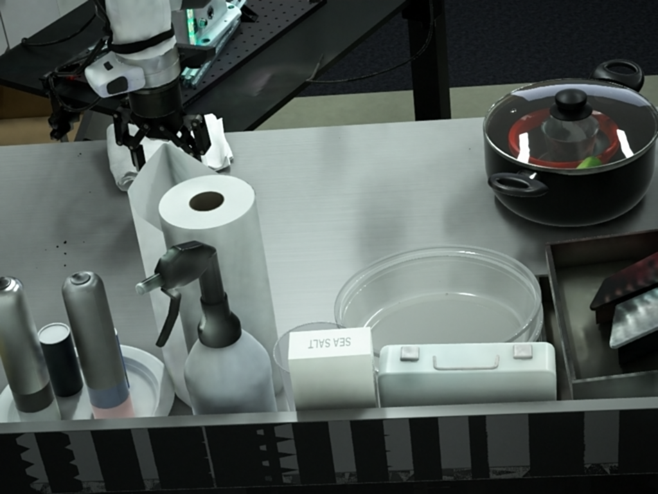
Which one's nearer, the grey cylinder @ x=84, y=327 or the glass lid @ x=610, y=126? grey cylinder
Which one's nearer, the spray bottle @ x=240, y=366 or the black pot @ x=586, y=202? spray bottle
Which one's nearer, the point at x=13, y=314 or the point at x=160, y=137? point at x=13, y=314
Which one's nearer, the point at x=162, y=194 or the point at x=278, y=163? point at x=162, y=194
